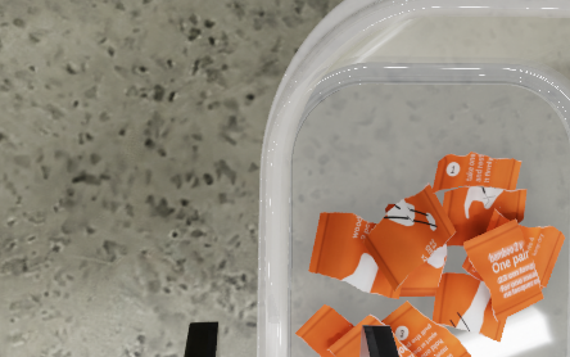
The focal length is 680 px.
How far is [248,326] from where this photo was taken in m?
0.212

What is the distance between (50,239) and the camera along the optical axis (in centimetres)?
19.8

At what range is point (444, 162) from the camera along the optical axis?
213mm

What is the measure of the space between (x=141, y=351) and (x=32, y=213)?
0.172ft

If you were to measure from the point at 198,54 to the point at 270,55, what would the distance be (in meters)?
0.022

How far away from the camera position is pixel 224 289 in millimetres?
209

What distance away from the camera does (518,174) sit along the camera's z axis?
0.218 m

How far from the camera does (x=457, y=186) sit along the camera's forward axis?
213 mm

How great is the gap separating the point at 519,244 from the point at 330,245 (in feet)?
0.185

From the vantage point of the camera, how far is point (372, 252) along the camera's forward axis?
202mm

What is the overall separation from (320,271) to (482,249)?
49 mm

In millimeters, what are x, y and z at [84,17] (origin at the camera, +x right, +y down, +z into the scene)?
(-58, -47, 193)

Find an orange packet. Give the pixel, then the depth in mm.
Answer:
(505,247), 208 mm

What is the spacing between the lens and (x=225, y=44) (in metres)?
0.202

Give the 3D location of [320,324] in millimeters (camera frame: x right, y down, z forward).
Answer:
(11, 44, 210)
